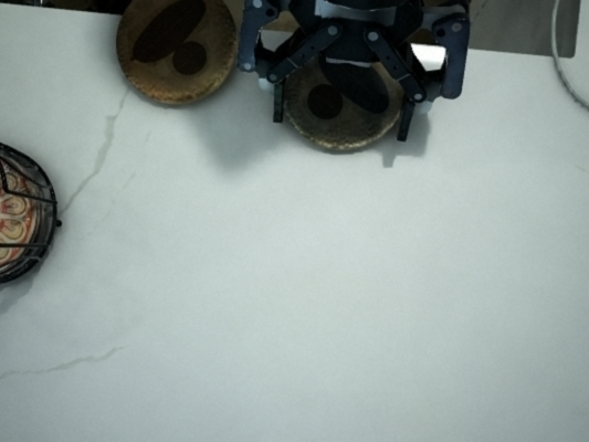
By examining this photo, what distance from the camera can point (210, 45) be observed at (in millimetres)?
476

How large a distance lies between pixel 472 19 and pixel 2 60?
2.430 ft

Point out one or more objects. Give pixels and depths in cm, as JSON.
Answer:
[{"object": "round coaster", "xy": [197, 52], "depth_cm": 47.7}, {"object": "cable", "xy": [566, 82], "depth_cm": 46.5}]

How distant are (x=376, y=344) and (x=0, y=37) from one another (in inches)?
16.00

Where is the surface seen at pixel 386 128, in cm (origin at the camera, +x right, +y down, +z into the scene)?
(7.2, -7.2, 46.5)

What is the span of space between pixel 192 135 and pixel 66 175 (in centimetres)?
11.2

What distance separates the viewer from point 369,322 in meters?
0.47

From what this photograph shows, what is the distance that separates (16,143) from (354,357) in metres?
0.33

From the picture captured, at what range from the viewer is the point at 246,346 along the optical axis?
476 millimetres

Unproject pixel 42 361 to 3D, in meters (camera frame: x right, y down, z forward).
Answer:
(-0.209, 0.117, 0.485)

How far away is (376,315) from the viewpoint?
0.47 m

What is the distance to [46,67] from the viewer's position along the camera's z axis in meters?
0.49

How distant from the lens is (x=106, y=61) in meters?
0.49

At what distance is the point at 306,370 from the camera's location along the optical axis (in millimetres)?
472

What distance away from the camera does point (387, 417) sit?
467mm
